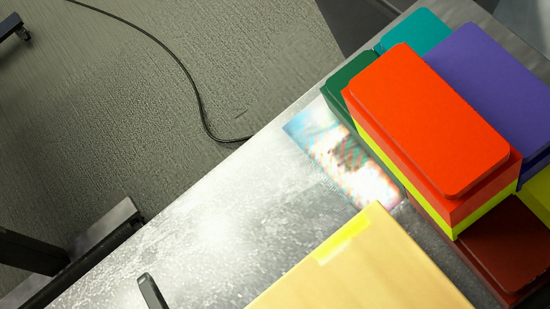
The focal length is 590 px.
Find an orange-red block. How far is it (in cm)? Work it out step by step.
Pixel: (444, 125)
Edges: (372, 62), (491, 197)
Size in the image = sqrt((491 - 372)^2 + (197 - 62)^2) = 180 px
Physical size: about 19.6 cm
Distance = focal length * physical size / size in the image = 590 * 19.6 / 180 = 64.2 cm
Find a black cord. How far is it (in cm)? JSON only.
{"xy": [76, 2], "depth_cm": 237.7}
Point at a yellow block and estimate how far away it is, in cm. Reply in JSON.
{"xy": [454, 232], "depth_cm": 68.0}
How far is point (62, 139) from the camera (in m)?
2.158
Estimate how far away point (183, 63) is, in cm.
211.9
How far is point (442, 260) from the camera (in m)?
0.776
